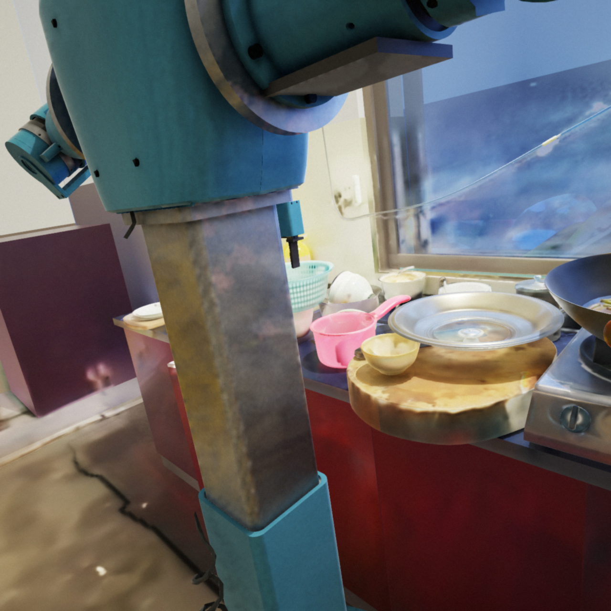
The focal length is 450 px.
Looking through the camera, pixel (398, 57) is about 29.2 cm away.
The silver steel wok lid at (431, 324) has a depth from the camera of 103.6 cm.
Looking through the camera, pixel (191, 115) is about 38.1 cm away.
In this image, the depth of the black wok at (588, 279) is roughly 86.3 cm.
